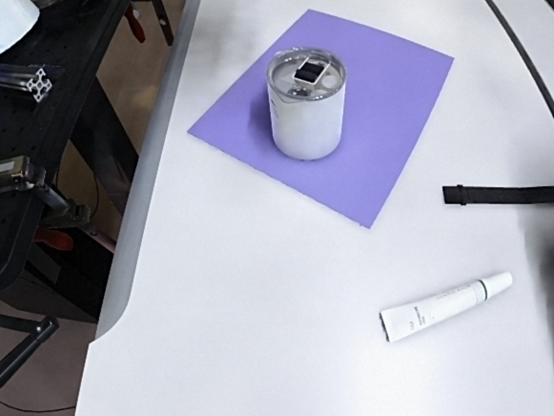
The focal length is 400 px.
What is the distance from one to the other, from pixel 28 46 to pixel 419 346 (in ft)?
2.071

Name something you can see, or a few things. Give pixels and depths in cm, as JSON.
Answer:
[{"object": "purple sheet", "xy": [394, 82], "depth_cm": 52.4}, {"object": "white tube", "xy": [416, 316], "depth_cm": 35.8}, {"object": "white mug", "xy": [294, 126], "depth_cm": 41.6}]

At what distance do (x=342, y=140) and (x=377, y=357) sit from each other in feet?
0.834

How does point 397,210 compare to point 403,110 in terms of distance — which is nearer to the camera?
point 397,210

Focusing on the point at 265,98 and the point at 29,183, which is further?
the point at 265,98

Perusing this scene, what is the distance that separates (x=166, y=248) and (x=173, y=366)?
0.427 ft

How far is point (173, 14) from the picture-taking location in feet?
6.146

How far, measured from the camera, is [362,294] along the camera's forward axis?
386 mm

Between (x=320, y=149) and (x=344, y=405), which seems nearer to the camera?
(x=344, y=405)

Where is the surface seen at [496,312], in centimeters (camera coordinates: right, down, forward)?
(23.0, 11.1, 36.5)

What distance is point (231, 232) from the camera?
42.7 cm

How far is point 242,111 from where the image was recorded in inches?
20.10

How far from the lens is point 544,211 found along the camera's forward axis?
1.361 feet

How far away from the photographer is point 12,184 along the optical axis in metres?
0.326

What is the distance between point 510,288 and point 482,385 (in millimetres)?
107

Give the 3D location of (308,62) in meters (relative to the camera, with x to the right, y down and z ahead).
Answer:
(0.038, -0.158, 0.417)

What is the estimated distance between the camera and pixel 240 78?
542mm

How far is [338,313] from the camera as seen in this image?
1.241 feet
